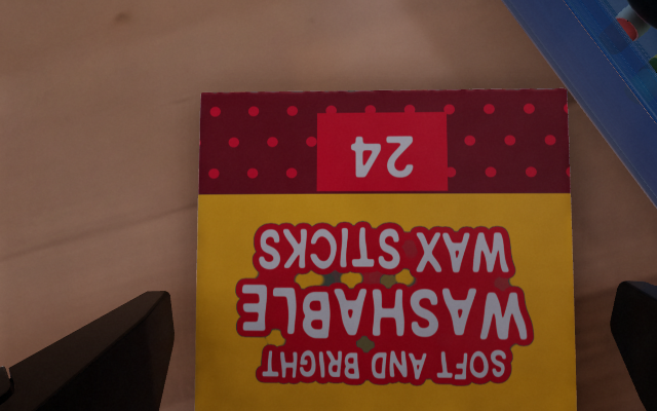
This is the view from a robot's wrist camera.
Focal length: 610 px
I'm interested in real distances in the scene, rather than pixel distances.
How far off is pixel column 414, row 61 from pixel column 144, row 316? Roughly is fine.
0.09 m
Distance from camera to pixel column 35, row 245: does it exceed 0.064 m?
yep
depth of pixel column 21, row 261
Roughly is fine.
0.15 m
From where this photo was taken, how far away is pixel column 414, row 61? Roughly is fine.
0.15 m
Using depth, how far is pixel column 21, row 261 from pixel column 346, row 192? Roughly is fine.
0.09 m
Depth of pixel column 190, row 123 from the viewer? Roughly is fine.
0.15 m
